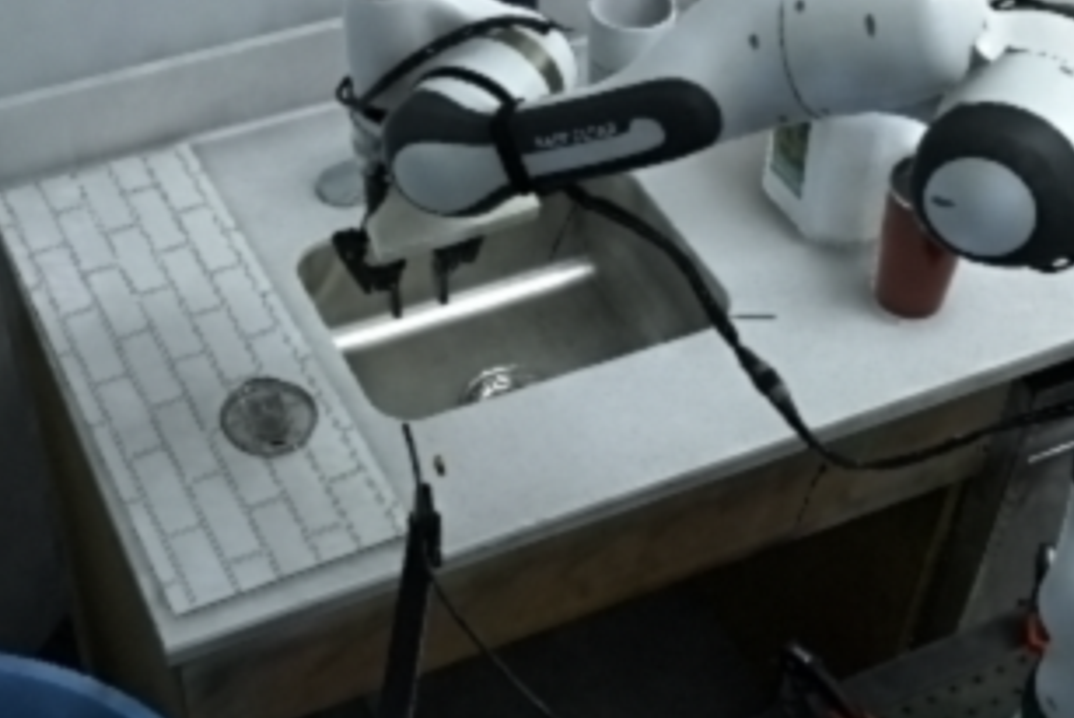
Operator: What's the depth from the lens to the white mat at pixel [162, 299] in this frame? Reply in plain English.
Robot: The depth is 5.9 feet.
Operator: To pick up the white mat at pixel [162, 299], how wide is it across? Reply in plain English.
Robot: Somewhere near 0.7 feet.
